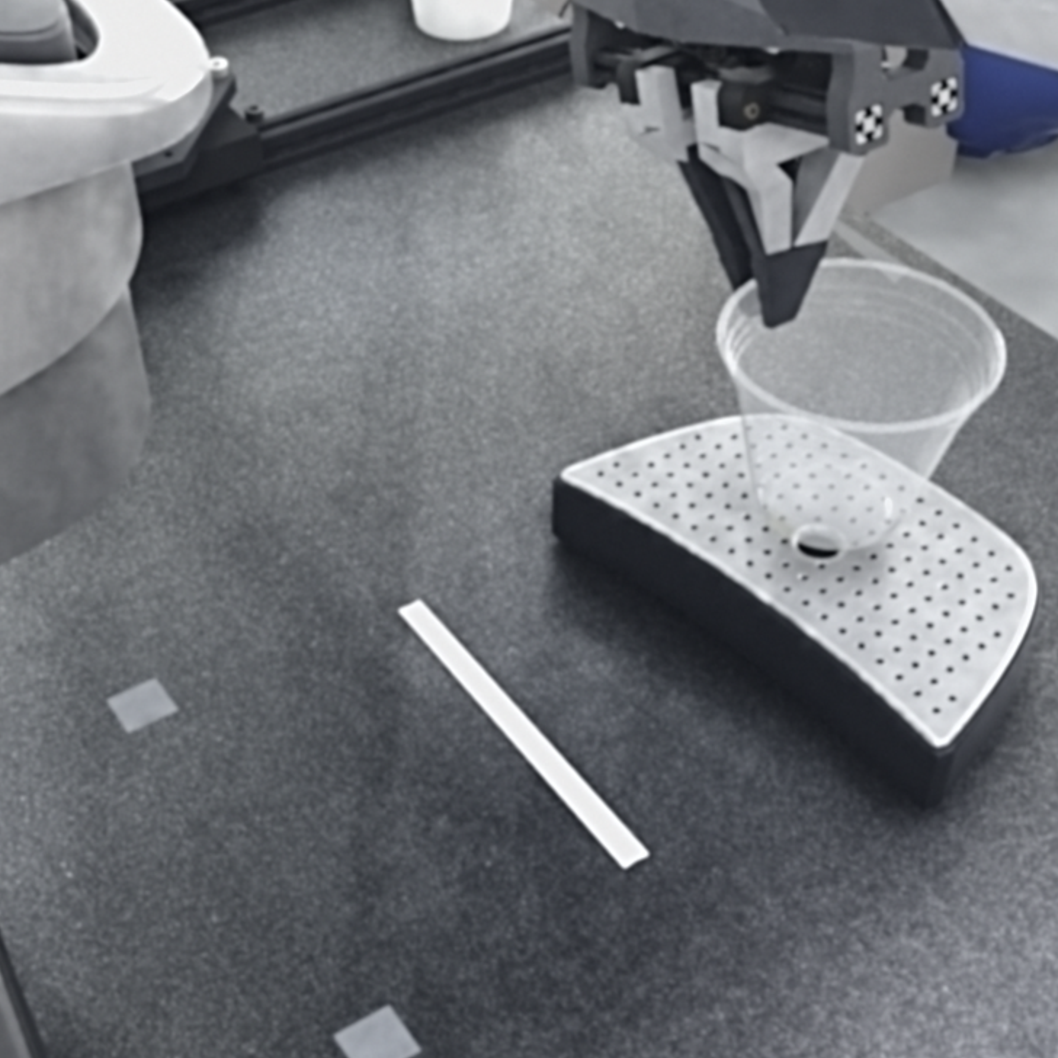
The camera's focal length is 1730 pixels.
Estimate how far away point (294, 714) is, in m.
0.636
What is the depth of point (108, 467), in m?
0.400
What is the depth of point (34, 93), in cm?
32.5
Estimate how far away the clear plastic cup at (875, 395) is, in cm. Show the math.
True span ≈ 8.9 cm
Endpoints: (742, 428), (1004, 364)
Apparent span = √((1004 - 742)² + (428 - 364)²) = 270 px
Distance from the camera = focal length · true span / apparent span = 1730 · 8.9 / 270 = 57.0 cm
